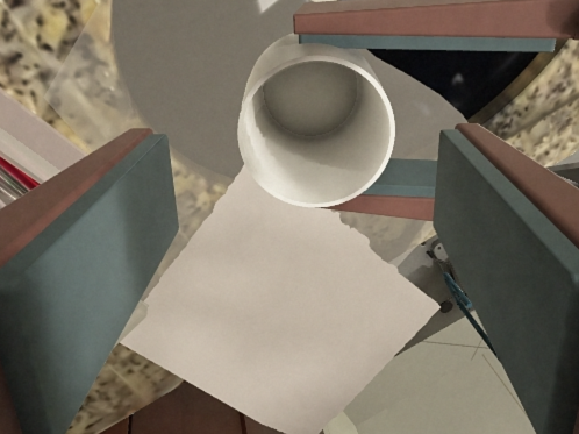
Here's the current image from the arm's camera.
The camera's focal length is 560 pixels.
### What is the distance between the camera and the small cup @ (343, 134)? Give it in centimeters.
17.3

### What's the depth to the white paper sheet @ (234, 294)? Give it in centimeters.
43.7

### Check which of the clear plastic box @ (49, 156) and point (290, 150) is farther from the camera.
clear plastic box @ (49, 156)

